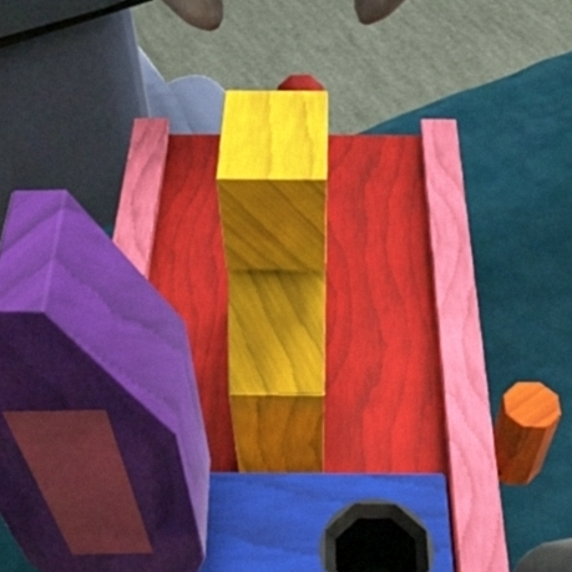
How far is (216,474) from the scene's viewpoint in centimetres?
11.2

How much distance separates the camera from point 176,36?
67.19 inches

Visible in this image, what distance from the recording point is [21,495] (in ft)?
0.275

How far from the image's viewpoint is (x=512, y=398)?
24.2cm

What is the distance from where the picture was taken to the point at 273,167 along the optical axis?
0.459 feet

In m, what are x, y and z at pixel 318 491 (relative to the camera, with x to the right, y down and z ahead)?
(0.004, 0.024, 0.110)

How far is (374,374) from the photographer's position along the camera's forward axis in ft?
0.633

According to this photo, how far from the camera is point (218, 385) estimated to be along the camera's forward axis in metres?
0.192

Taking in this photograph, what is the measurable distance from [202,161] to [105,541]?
15.5 cm

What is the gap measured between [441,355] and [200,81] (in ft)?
2.946

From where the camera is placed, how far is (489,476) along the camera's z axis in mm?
172

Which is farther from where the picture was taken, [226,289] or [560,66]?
[560,66]

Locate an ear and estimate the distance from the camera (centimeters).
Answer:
(81, 383), 7.0 centimeters

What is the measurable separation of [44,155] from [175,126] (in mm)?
117

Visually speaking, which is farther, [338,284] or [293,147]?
[338,284]

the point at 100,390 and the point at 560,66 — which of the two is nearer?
the point at 100,390

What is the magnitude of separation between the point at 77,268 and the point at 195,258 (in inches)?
5.71

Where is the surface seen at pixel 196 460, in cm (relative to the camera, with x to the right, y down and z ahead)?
(-0.9, 1.7, 8.9)
